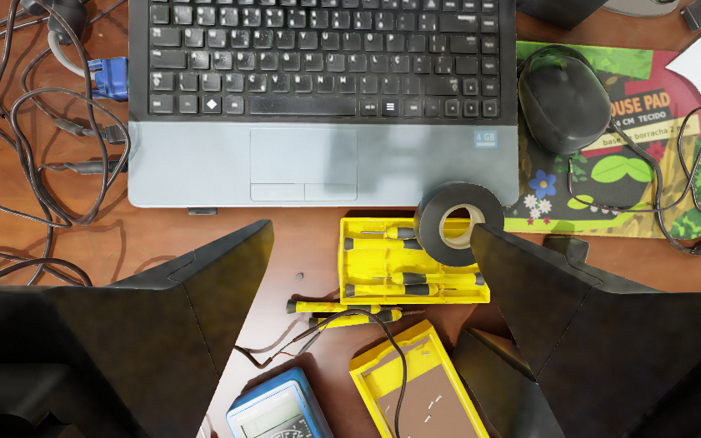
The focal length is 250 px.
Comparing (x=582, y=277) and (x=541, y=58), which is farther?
(x=541, y=58)

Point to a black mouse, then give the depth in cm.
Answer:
[574, 108], 21.8 cm

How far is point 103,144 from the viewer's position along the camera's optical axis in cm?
21.2

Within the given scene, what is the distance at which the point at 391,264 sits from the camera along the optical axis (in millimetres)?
241

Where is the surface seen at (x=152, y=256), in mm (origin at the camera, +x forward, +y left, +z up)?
(241, 180, -35)

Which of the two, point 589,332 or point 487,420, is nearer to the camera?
point 589,332

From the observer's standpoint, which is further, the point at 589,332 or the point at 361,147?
the point at 361,147

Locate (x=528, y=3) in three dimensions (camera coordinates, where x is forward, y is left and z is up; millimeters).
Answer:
(247, -177, 212)

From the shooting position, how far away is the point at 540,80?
0.752 ft

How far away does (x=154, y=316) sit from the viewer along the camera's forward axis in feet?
0.172

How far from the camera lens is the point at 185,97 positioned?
222 mm

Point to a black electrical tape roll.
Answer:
(474,197)

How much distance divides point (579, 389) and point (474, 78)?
0.790 ft

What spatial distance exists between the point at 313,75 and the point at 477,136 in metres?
0.154

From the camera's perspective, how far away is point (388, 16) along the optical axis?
0.740 ft

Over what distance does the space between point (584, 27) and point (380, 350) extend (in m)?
0.388

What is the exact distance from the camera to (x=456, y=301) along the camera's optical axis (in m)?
0.227

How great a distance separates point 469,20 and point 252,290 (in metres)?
0.282

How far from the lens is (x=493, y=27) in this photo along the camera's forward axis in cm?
22.6
